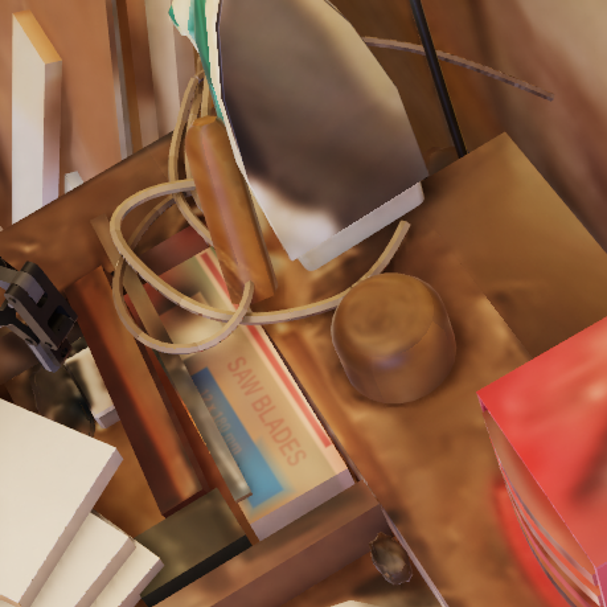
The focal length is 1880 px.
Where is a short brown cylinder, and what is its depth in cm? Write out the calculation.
Position in the image: (392, 325)
Opposite edges: (372, 276), (414, 400)
Size in the image = sqrt((414 - 372)^2 + (400 - 276)^2) = 131 px
Actual size: about 8.2 cm
Distance = focal length * actual size / size in the image = 1880 * 8.2 / 131 = 117.7 cm
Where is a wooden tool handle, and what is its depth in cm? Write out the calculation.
Position in the image: (238, 232)
Opposite edges: (201, 117), (257, 302)
Size in the image = sqrt((257 - 201)^2 + (302 - 117)^2) = 193 px
Actual size: about 12.9 cm
Distance = focal length * actual size / size in the image = 1880 * 12.9 / 193 = 125.7 cm
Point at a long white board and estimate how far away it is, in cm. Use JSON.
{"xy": [45, 101], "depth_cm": 164.2}
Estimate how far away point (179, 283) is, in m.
1.28
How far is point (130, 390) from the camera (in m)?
1.24
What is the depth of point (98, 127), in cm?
158.6
